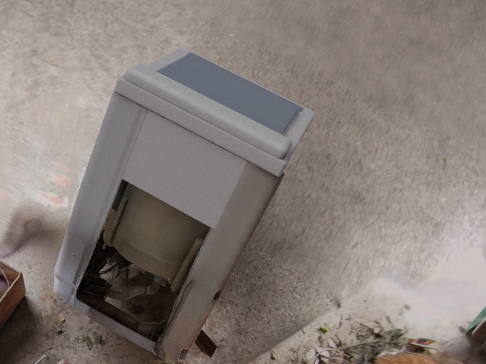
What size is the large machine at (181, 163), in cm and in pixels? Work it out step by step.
Real size ≈ 102.6 cm
Endpoints: (99, 324), (230, 70)
Apparent size = √((230 - 99)² + (324 - 70)²) = 286 px
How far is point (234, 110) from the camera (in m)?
1.964
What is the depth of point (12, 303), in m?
2.460
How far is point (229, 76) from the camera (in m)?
2.236
